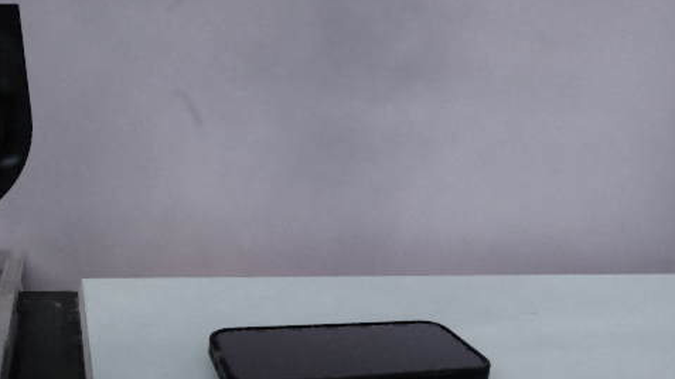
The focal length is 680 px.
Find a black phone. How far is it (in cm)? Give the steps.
Position in the image: (319, 347)
Opposite edges: (215, 367), (485, 357)
Size in the image = sqrt((485 - 215)^2 + (367 - 357)^2) = 270 px
Actual size ≈ 15.5 cm
Depth = focal length * actual size / size in the image = 680 * 15.5 / 270 = 39.0 cm
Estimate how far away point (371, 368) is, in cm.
36.6
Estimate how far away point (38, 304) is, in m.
0.484
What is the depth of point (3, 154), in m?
0.225
